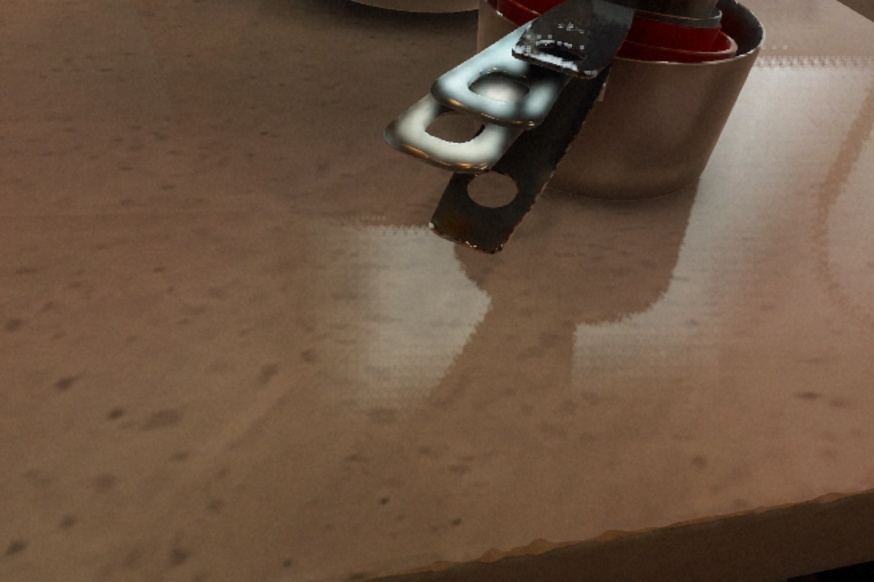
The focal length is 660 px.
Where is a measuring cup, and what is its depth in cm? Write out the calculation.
Location: (405, 132)
Opposite edges: (396, 116), (500, 157)
Apparent size = √((500 − 396)² + (157 − 116)²) = 112 px
True size ≈ 1.9 cm
Distance from the camera = focal length × true size / apparent size = 660 × 1.9 / 112 = 11.2 cm
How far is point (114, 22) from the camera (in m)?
0.24
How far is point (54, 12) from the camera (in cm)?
23.9
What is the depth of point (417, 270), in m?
0.16
